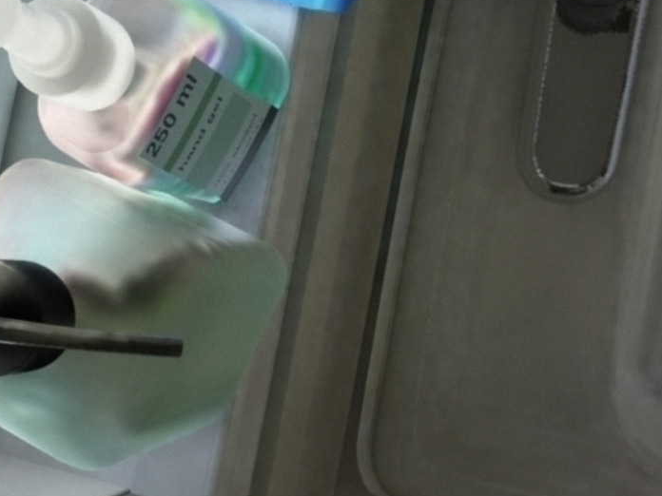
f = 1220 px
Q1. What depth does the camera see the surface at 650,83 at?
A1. About 681 millimetres.

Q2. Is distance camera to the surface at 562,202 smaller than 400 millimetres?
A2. Nope.

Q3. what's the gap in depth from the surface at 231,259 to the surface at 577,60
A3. About 309 millimetres.

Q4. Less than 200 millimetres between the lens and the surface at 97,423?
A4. Nope.

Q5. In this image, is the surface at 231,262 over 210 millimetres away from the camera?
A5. Yep.

